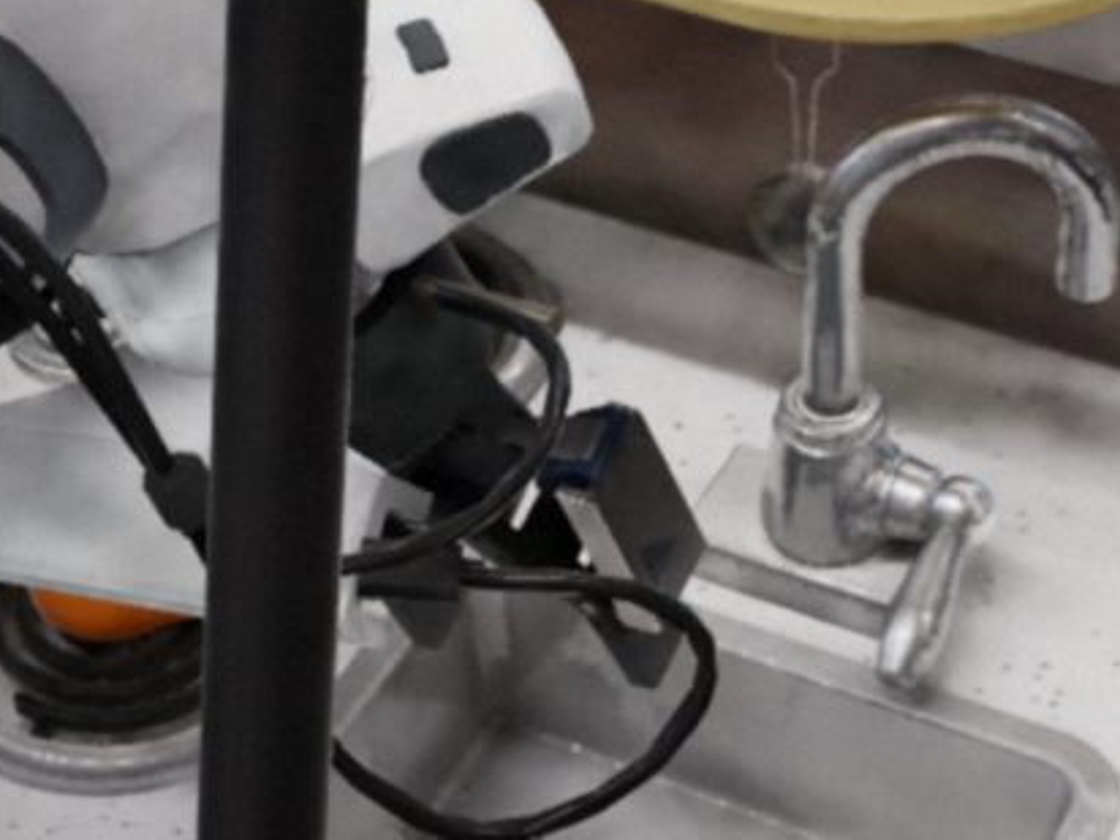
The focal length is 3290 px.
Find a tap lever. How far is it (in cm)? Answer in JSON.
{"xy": [928, 512], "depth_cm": 107.9}
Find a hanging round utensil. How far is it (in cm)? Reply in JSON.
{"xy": [784, 188], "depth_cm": 114.1}
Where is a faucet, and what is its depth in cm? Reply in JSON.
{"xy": [871, 153], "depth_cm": 100.4}
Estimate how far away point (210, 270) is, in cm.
76.3
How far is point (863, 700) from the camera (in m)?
1.079
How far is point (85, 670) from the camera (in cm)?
107.7
